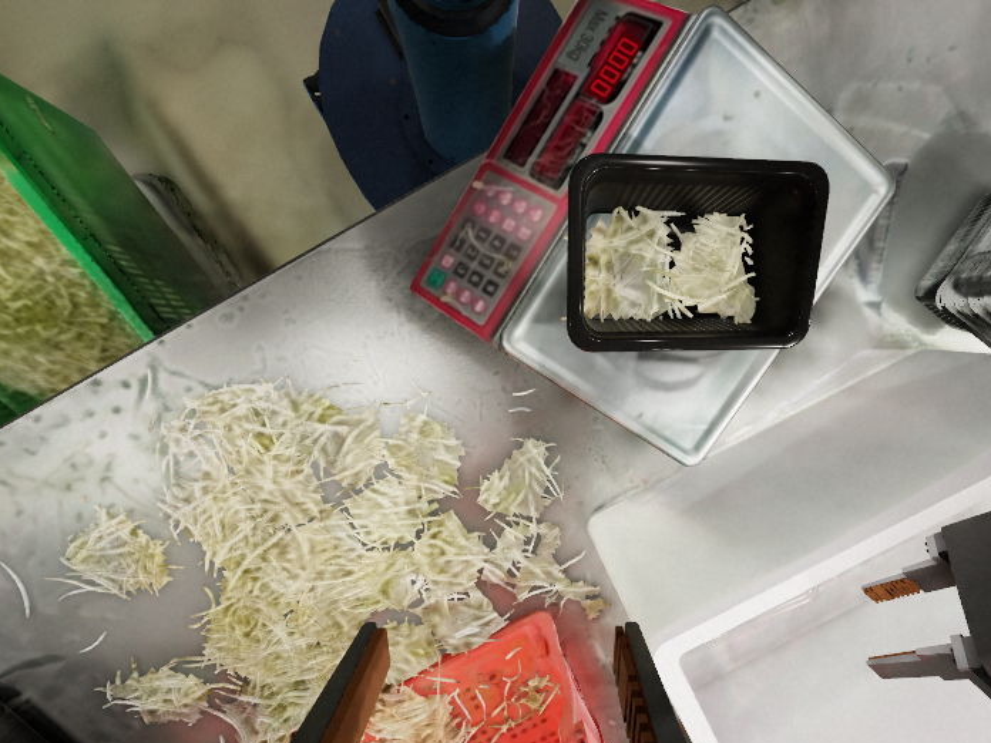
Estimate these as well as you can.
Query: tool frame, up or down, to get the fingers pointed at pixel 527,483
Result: down
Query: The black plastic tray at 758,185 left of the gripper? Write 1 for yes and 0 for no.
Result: 0
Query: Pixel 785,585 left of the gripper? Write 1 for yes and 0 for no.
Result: 0
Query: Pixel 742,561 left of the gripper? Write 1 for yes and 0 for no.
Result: 0
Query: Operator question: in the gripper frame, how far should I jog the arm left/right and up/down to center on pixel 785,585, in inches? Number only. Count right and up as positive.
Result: 7.6, -4.1
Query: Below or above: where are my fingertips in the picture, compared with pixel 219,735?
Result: above
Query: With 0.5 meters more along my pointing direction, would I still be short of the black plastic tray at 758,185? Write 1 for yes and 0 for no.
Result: 0
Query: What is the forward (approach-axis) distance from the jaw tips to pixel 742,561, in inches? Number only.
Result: 7.3
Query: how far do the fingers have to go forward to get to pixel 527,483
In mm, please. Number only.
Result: 328
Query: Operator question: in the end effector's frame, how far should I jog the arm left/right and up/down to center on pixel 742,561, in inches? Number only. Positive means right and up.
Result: 7.0, -4.2
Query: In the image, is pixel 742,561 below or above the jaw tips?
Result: above
